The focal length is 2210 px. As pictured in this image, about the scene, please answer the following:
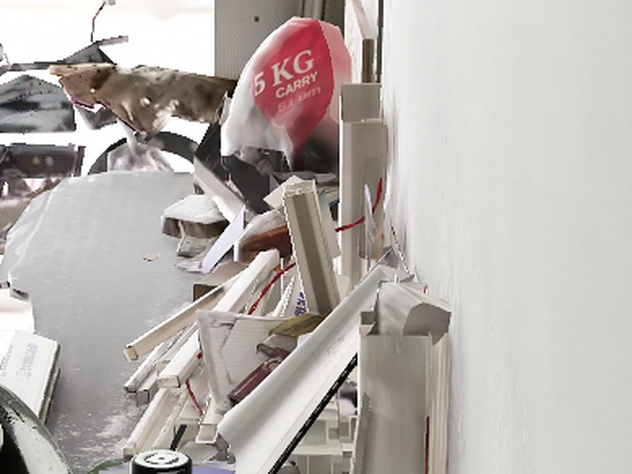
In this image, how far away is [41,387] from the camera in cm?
244.1

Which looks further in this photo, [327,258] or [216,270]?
[216,270]

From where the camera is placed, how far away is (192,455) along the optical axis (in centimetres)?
230.8

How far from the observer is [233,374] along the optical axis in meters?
2.366

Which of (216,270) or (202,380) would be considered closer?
(202,380)

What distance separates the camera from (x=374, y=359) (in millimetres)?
1827

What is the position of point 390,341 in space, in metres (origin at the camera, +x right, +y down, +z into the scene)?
(0.061, 0.086, 1.824)

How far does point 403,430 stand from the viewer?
1839 millimetres

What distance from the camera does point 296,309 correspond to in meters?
2.546

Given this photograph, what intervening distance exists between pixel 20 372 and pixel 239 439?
44.7 centimetres

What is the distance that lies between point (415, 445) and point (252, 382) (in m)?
0.512

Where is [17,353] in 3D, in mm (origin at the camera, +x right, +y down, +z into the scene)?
(-347, 135, 2557)

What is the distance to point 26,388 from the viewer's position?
7.985 feet

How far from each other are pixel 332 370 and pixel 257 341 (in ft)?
1.594

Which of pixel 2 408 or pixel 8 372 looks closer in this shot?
pixel 2 408

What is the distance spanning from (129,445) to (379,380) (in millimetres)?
536

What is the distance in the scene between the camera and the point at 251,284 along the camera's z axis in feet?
9.104
